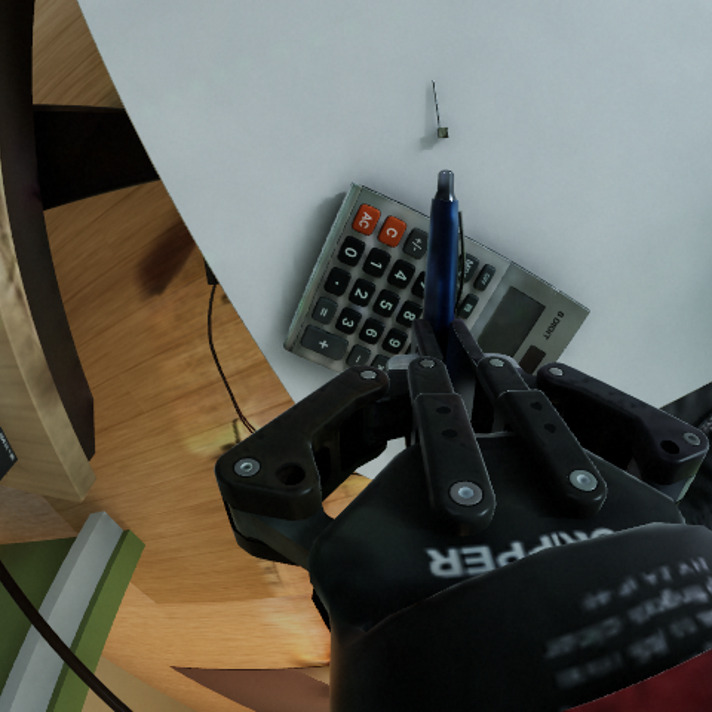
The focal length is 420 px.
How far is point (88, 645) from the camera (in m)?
1.01
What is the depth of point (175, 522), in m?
1.45
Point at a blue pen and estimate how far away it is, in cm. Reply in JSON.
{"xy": [445, 209], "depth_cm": 14.0}
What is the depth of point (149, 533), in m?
1.50
